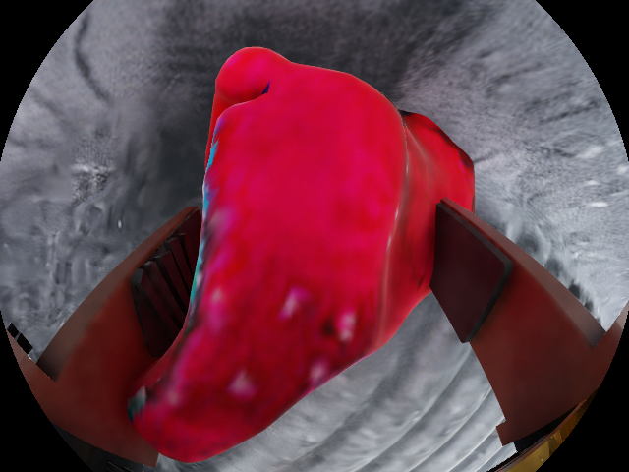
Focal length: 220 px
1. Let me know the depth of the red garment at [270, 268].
2.7 centimetres
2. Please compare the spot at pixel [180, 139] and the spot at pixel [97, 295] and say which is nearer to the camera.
the spot at pixel [97, 295]
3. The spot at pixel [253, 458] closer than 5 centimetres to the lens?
no
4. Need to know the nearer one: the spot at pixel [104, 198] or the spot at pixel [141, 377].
the spot at pixel [141, 377]
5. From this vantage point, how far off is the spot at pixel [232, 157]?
2.6 centimetres
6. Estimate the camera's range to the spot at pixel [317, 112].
2.4 centimetres
